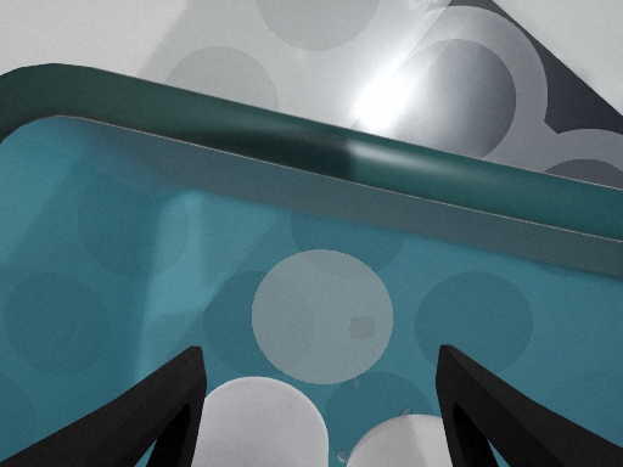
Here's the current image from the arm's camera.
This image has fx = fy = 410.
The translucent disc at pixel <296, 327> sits 183 mm from the camera.
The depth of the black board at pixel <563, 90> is 167 mm.
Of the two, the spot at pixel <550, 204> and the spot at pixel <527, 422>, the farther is the spot at pixel <550, 204>.
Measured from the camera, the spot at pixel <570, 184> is 91 mm away.
